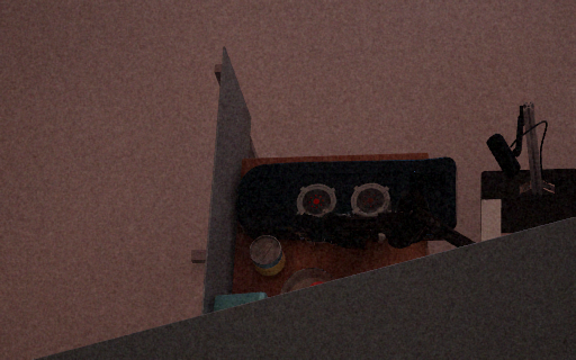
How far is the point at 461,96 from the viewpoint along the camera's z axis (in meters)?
4.757

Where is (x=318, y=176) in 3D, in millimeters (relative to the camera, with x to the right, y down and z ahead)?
(64, -8, 3842)

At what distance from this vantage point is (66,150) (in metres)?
4.878

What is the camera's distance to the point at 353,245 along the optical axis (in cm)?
374.7

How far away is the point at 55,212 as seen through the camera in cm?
479.5

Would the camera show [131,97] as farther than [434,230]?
Yes

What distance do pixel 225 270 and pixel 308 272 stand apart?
17.2 cm

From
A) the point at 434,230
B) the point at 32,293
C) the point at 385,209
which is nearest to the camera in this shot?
the point at 434,230

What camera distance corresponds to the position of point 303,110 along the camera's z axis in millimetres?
4815

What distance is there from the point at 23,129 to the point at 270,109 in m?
0.667

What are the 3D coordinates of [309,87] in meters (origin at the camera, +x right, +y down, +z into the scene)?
(0.057, -0.242, 4.846)

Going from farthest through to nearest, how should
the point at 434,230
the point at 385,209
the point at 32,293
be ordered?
the point at 32,293 → the point at 385,209 → the point at 434,230

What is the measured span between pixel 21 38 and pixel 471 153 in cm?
129.5

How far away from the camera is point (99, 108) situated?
4923mm

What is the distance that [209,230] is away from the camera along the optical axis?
364.4cm

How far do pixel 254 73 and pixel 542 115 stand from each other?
76.8 centimetres

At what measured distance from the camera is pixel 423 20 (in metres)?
4.884

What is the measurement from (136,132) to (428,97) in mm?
768

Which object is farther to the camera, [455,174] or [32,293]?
[32,293]

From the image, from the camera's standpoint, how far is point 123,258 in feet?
15.413

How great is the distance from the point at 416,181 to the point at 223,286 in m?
0.456

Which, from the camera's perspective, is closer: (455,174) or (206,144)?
(455,174)

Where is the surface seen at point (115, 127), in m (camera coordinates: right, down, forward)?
(-0.455, -0.138, 4.886)
